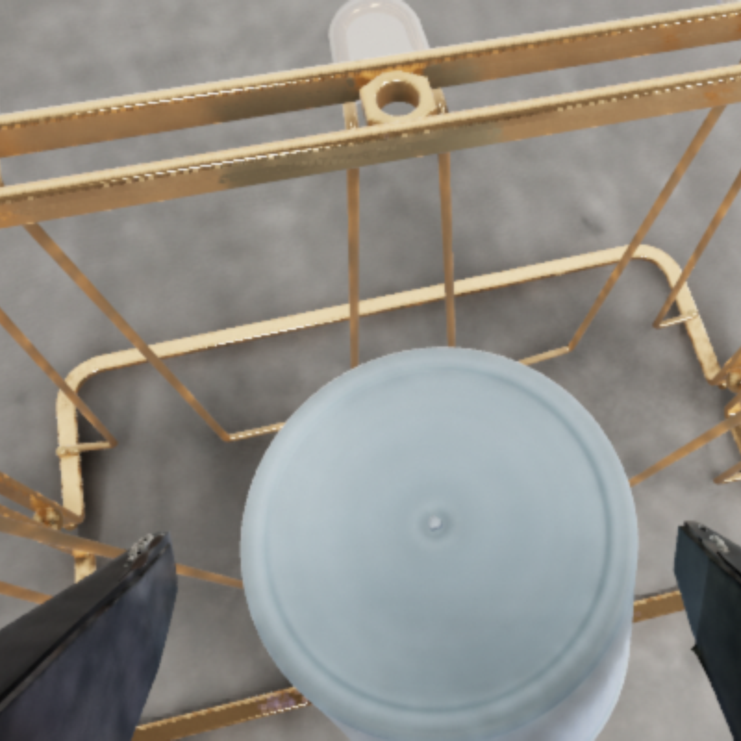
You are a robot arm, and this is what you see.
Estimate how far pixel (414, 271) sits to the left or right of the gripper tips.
Left 0.2 centimeters

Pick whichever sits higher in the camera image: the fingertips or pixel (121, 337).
Pixel (121, 337)

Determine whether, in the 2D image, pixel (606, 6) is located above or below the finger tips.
Above

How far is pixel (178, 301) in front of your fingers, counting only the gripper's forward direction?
Roughly 17.3 centimeters

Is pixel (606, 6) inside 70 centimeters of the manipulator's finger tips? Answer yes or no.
Yes

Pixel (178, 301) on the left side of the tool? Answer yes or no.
Yes

